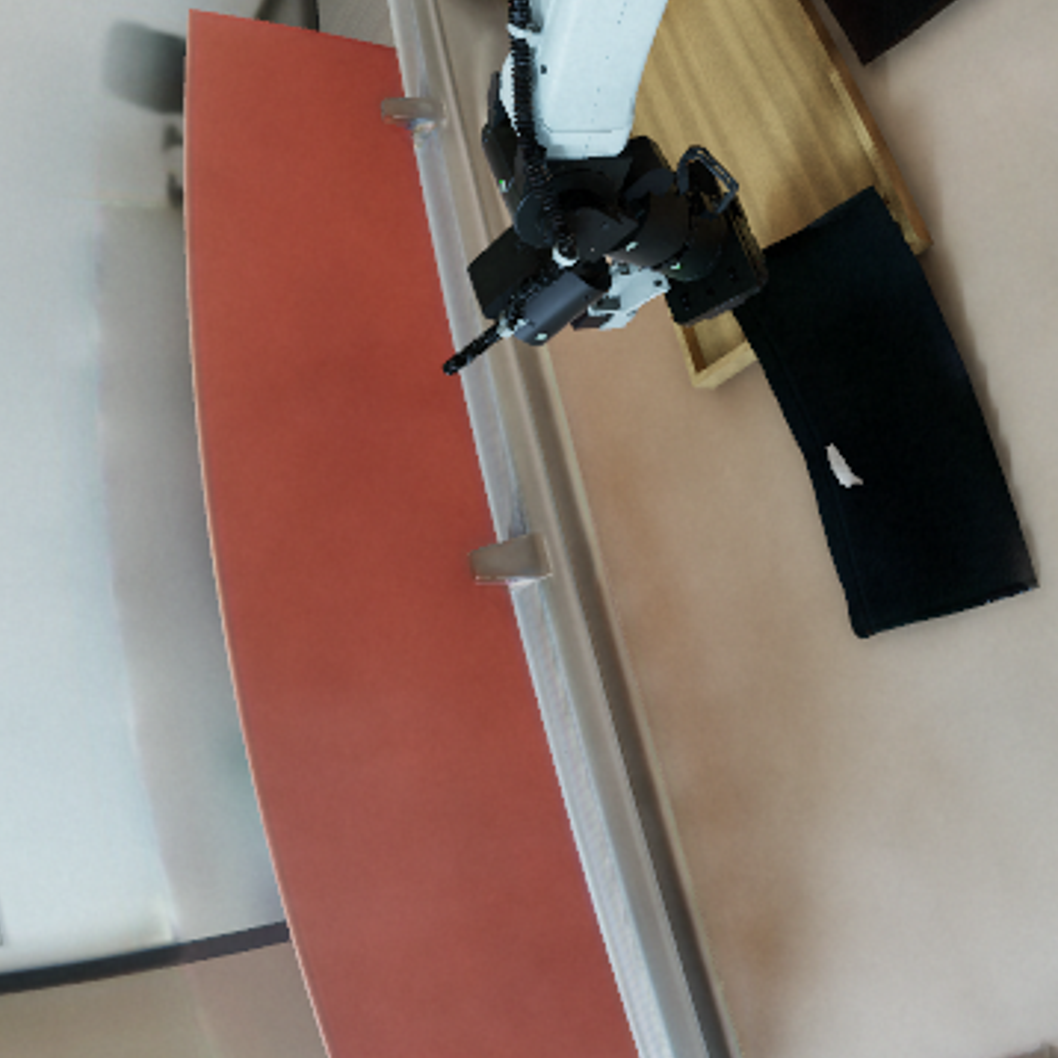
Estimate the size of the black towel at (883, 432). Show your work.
Physical size ≈ 30.5 cm
Edge pixels: (805, 228), (953, 614)
Size in pixels = √((953 - 805)² + (614 - 228)²) = 413 px
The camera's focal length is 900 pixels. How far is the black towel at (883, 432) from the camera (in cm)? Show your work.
Depth = focal length × physical size / size in pixels = 900 × 30.5 / 413 = 66.5 cm
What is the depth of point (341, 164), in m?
1.002
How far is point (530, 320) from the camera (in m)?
0.537
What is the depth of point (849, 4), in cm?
64.5
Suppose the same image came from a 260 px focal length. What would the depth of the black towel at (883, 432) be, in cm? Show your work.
Depth = focal length × physical size / size in pixels = 260 × 30.5 / 413 = 19.2 cm
